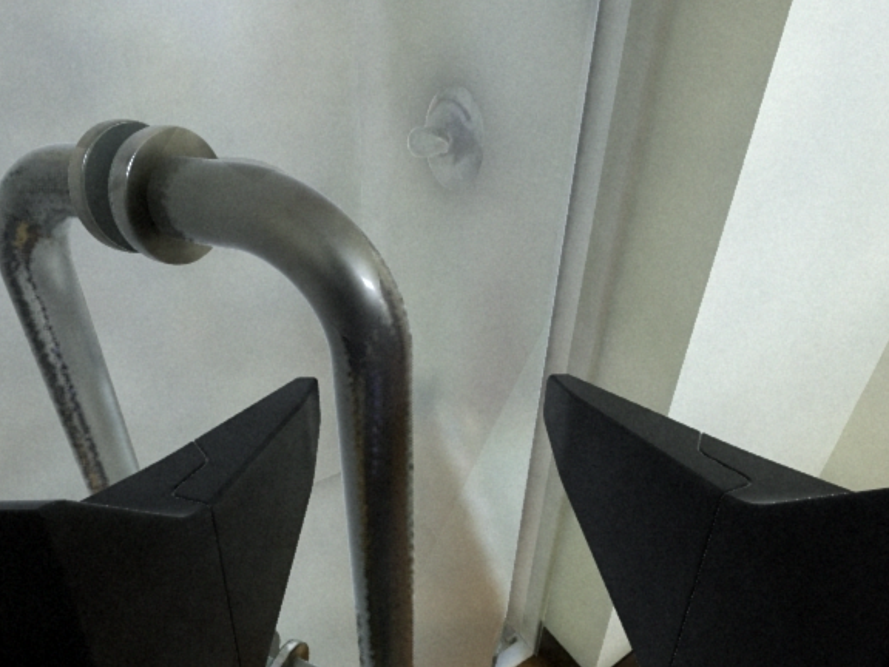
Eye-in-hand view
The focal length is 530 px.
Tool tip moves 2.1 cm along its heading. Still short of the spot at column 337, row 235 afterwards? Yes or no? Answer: No
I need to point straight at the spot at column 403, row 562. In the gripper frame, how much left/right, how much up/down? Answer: Left by 0.6 cm, down by 5.9 cm
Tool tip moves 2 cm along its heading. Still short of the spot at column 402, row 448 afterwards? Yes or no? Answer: No
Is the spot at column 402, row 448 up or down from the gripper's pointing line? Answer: Down
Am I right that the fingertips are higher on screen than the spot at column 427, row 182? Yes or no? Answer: No
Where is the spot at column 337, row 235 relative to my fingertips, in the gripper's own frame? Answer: Left by 1.9 cm, up by 3.2 cm, forward by 0.9 cm
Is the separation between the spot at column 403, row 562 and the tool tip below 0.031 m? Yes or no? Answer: No
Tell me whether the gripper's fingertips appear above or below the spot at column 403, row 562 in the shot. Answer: Above
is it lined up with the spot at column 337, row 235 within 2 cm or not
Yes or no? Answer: No
